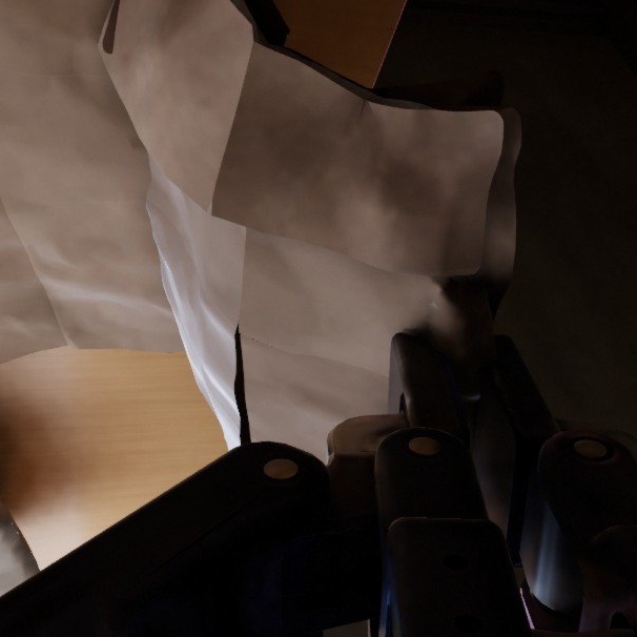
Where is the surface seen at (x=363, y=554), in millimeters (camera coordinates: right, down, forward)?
(5, 29, 121)

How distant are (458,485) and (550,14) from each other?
45.61 inches

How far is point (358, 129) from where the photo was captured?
14.9cm

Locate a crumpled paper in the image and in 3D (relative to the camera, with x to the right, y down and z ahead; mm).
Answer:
(371, 220), at (8, -15, 148)

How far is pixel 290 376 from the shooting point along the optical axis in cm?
18.4

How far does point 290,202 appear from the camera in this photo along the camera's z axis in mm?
153

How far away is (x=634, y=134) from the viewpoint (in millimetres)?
1091

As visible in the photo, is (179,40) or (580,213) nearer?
(179,40)

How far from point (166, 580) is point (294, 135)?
0.249 feet

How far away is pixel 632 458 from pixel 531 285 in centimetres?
77.9

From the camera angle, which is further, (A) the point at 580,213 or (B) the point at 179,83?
(A) the point at 580,213

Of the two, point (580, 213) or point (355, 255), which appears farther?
point (580, 213)

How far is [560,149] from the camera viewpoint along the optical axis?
1.035 metres

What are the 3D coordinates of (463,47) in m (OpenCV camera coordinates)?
(0.161, -0.303, 1.112)

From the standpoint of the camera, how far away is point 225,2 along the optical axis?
14.9 centimetres

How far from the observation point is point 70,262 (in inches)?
8.82

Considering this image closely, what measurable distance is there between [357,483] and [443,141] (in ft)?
0.167

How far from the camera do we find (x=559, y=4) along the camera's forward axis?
46.47 inches
